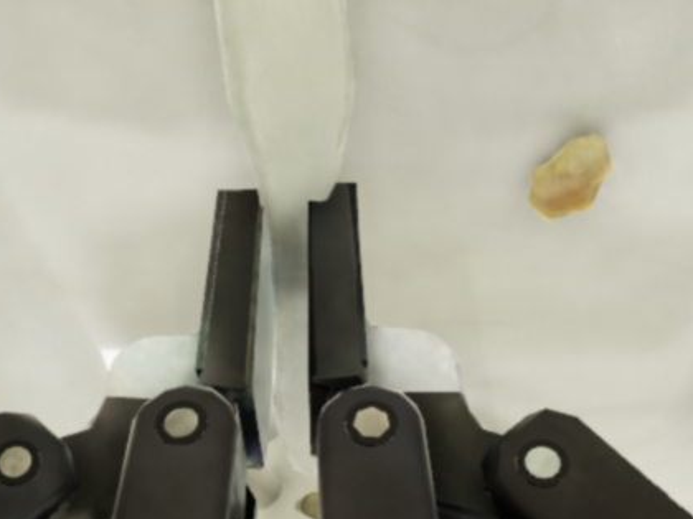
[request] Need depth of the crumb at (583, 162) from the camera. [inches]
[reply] 5.4
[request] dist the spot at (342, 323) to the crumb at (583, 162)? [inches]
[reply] 2.7
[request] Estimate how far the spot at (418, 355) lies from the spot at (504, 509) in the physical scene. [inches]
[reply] 1.0
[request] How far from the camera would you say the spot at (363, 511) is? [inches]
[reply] 2.9
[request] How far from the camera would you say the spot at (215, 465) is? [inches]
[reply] 3.1
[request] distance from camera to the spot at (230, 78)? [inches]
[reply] 3.7
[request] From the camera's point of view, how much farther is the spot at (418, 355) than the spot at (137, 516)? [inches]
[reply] 0.9
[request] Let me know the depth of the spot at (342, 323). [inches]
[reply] 3.7
